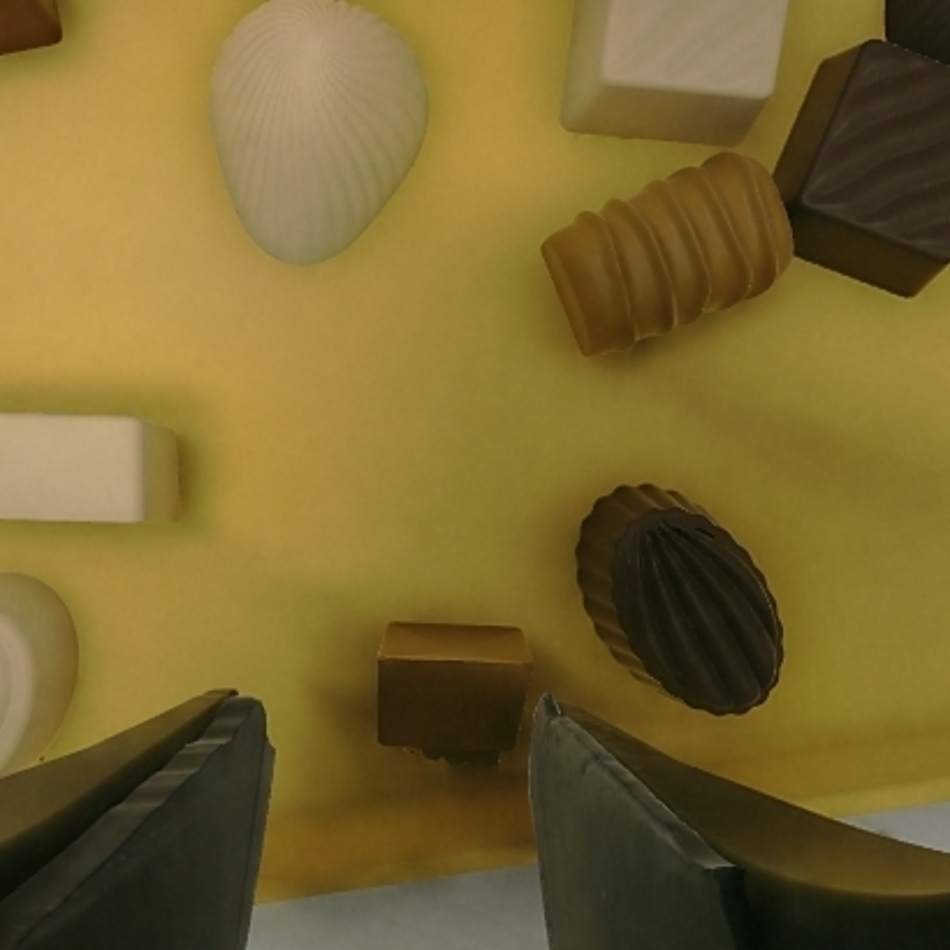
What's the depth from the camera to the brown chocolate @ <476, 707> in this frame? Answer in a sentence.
The depth is 12.9 centimeters.
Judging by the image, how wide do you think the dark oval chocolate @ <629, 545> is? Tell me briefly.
Close to 3.6 centimeters.
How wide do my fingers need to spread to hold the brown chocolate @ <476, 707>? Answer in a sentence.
My estimate is 2.0 centimeters.
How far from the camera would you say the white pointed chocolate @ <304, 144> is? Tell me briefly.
Approximately 13.0 centimeters.
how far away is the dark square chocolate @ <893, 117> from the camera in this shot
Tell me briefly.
Somewhere near 12.6 centimeters.
